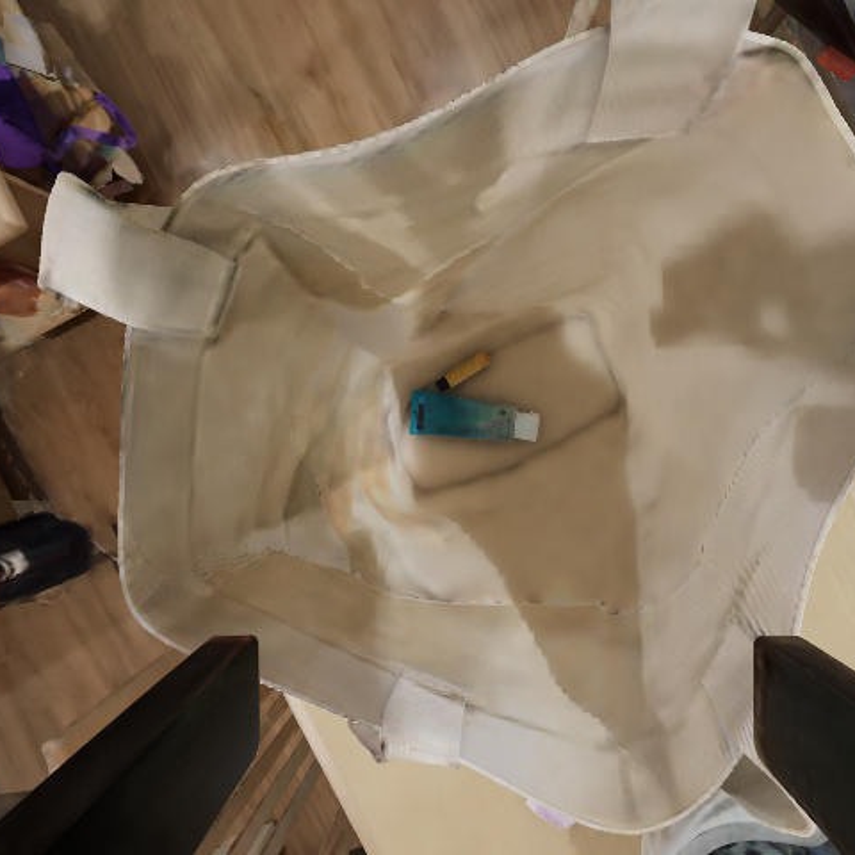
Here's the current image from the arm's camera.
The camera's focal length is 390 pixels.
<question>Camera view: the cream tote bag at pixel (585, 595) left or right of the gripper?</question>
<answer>right</answer>
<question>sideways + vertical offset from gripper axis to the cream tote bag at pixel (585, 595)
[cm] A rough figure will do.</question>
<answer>right by 7 centimetres, then down by 7 centimetres</answer>
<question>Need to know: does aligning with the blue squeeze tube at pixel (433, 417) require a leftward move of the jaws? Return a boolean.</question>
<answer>true</answer>
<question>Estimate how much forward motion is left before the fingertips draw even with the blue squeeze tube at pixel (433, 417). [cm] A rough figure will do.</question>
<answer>approx. 37 centimetres</answer>
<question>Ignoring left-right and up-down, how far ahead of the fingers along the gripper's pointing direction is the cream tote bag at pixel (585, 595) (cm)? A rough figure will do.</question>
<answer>approx. 18 centimetres</answer>
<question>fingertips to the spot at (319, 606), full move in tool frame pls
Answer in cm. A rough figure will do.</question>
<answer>left by 8 centimetres, then down by 5 centimetres, then forward by 12 centimetres</answer>
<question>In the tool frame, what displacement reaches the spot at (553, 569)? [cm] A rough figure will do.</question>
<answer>right by 6 centimetres, then down by 6 centimetres, then forward by 20 centimetres</answer>
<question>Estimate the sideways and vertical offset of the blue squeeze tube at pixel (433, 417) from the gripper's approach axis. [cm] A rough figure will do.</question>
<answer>left by 4 centimetres, then up by 5 centimetres</answer>
